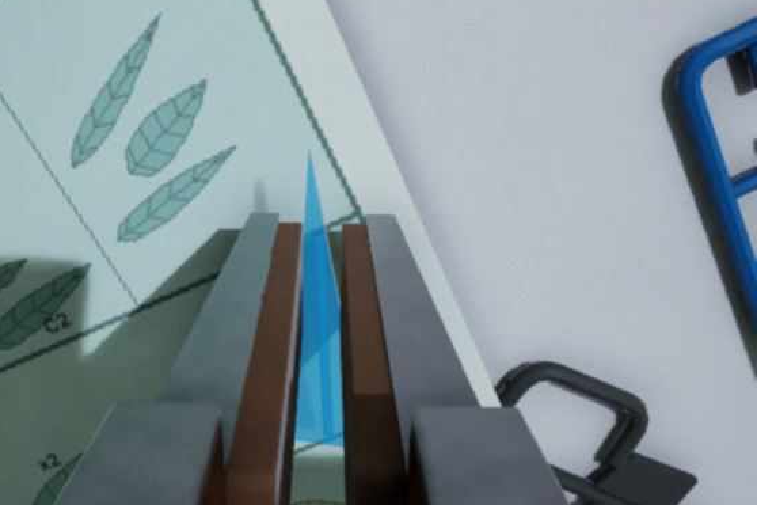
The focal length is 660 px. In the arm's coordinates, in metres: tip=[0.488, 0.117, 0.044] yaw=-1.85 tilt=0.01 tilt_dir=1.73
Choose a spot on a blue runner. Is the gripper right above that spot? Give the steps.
Blue runner: at (692, 71)
Where the gripper would land: (323, 235)
Error right in the picture ≈ 0.051 m
Error up in the picture ≈ 0.024 m
Picture right, in the arm's axes = (cos(yaw), sin(yaw)) = (cos(-1.85), sin(-1.85)) = (-0.276, -0.961)
Picture up, in the arm's axes = (-sin(yaw), cos(yaw)) = (0.961, -0.276)
Move = error right × picture right + error up × picture up = 0.051 × (-0.276, -0.961) + 0.024 × (0.961, -0.276) = (0.009, -0.056) m
Goal = tip + move = (0.488, 0.117) + (0.009, -0.056) = (0.497, 0.061) m
Length of the move = √(0.009² + (-0.056)²) = 0.057 m
Lined up (within 0.02 m)? 0.057 ≥ 0.02, so no
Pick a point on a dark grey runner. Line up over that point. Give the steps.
Dark grey runner: at (615, 486)
Where the gripper would land: (323, 235)
Error right in the picture ≈ 0.053 m
Error up in the picture ≈ -0.049 m
Picture right, in the arm's axes = (cos(yaw), sin(yaw)) = (cos(-1.85), sin(-1.85)) = (-0.276, -0.961)
Picture up, in the arm's axes = (-sin(yaw), cos(yaw)) = (0.961, -0.276)
Move = error right × picture right + error up × picture up = 0.053 × (-0.276, -0.961) + (-0.049) × (0.961, -0.276) = (-0.062, -0.037) m
Goal = tip + move = (0.488, 0.117) + (-0.062, -0.037) = (0.426, 0.080) m
Length of the move = √((-0.062)² + (-0.037)²) = 0.072 m
Lined up to begin with (within 0.02 m)? 0.072 ≥ 0.02, so no
